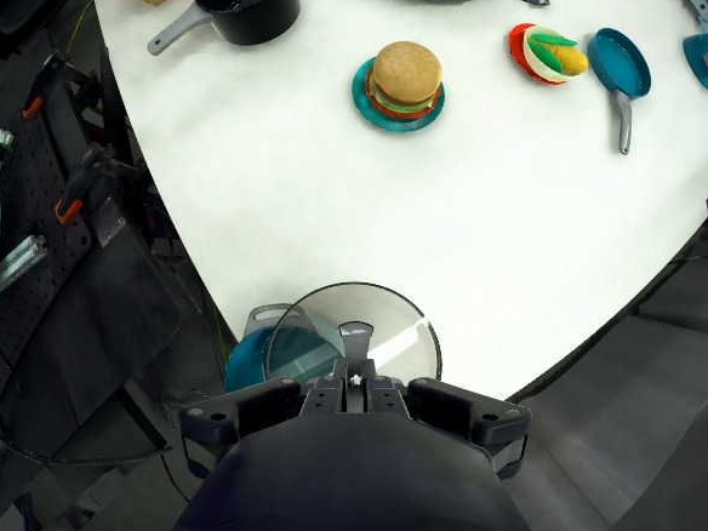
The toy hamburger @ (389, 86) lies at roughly 11 inches from the camera.
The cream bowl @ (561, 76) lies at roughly 11 inches from the camera.
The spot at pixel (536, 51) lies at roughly 12 inches from the camera.
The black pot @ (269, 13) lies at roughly 11 inches from the camera.
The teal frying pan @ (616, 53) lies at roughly 13 inches from the camera.
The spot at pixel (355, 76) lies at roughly 13 inches from the camera.
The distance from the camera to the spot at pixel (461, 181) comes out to 13 inches.
